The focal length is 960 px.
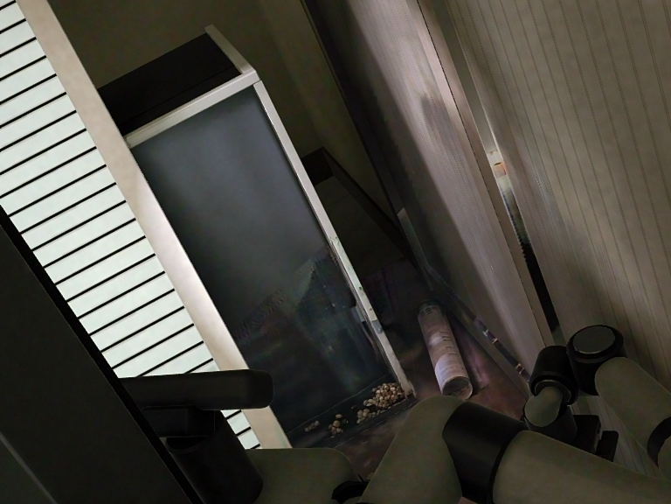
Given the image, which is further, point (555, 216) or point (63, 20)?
point (63, 20)

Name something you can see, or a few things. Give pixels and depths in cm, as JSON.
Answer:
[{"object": "pipe", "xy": [427, 311], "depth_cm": 206.9}]

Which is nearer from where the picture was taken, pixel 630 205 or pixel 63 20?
pixel 630 205

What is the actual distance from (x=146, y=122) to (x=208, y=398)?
888mm

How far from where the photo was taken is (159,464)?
2.514ft

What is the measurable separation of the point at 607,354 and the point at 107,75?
1.971 m

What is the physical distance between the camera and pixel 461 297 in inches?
78.52

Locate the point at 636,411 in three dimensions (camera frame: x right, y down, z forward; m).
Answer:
(0.307, 0.163, 0.974)

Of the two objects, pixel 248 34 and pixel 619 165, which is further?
pixel 248 34

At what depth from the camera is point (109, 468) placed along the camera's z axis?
0.719 metres

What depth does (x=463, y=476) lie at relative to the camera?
0.882m

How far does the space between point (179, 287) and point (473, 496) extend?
31.39 inches

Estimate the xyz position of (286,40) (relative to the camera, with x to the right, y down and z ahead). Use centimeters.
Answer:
(-13.1, -55.8, 252.5)

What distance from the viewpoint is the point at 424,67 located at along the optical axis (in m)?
1.362

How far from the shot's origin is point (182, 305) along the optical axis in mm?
1570

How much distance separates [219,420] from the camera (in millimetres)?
877

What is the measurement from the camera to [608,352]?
3.454ft

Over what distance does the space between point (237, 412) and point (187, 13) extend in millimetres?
1451
